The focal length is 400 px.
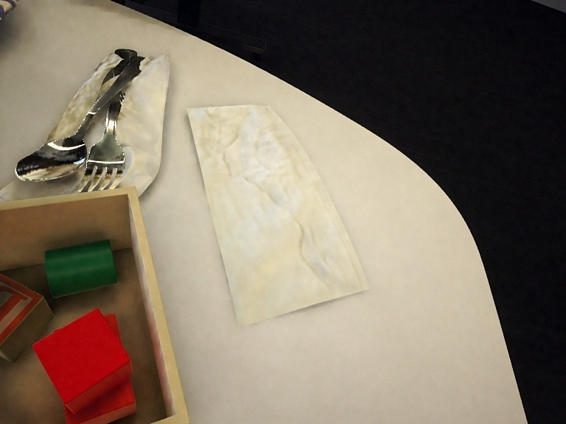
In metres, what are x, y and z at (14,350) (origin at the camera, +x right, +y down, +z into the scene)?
(-0.138, 0.071, 0.205)

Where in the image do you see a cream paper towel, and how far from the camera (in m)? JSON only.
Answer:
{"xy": [254, 210], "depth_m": 0.316}

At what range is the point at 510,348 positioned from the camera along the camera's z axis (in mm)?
1200

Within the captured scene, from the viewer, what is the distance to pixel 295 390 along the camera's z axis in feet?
0.81

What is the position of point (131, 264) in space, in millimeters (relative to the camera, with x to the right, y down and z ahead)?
(-99, 34, 261)

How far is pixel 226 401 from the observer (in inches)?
9.19

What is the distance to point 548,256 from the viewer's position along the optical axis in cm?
147.6

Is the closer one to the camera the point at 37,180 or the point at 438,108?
the point at 37,180

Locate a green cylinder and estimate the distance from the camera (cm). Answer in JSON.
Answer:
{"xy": [79, 272], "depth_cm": 22.4}

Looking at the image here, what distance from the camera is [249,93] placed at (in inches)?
15.62

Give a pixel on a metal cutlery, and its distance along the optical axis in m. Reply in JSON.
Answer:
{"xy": [55, 159], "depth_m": 0.290}

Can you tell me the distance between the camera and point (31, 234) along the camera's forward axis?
0.22 metres

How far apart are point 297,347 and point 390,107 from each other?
64.97 inches

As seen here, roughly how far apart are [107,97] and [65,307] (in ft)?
0.57

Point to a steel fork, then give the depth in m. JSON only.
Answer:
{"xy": [104, 150], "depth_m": 0.303}

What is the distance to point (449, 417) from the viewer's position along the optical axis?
10.37 inches

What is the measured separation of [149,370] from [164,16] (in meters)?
1.61

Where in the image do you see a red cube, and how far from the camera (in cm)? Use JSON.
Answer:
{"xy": [100, 367], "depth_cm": 17.1}

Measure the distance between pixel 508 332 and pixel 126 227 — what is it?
131.6cm

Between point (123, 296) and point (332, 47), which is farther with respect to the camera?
point (332, 47)

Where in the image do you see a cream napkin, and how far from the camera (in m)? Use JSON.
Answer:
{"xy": [138, 148], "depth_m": 0.312}

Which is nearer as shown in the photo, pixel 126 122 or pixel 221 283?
pixel 221 283

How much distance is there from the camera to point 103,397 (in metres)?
0.19
